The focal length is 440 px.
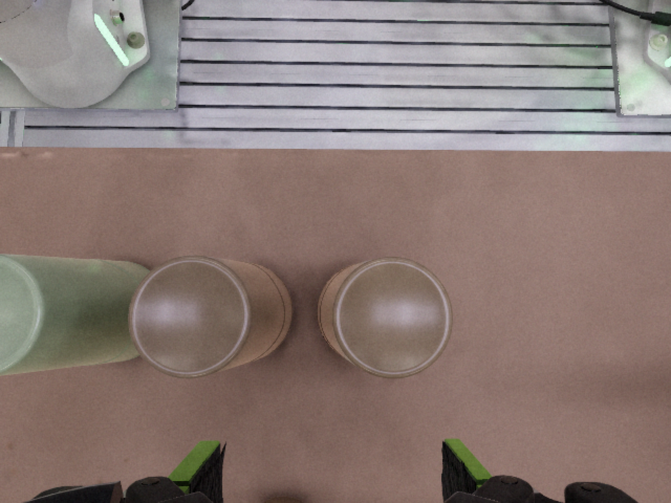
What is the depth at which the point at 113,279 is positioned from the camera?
321 millimetres

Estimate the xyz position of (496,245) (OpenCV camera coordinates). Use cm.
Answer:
(15.0, -0.5, 41.1)

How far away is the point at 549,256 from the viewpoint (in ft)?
1.350

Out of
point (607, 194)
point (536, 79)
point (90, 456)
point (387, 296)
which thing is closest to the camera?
point (387, 296)

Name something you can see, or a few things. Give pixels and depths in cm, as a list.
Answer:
- brown cup (403, 339): 24.0 cm

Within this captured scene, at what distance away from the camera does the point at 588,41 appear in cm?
58.8

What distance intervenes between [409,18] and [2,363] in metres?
0.578

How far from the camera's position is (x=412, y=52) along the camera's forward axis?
579 mm

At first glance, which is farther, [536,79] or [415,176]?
[536,79]

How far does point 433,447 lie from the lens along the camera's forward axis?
38.8cm

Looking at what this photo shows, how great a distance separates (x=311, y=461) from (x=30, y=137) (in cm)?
51.4

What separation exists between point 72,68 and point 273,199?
11.60 inches

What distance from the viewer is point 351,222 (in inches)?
16.16

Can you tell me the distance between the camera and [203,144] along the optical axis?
21.94 inches

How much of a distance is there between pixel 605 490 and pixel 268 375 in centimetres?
31.4

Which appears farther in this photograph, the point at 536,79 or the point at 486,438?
the point at 536,79

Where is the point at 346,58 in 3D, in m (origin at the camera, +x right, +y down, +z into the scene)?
(0.014, -0.253, 0.576)

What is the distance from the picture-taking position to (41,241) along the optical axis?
401 millimetres
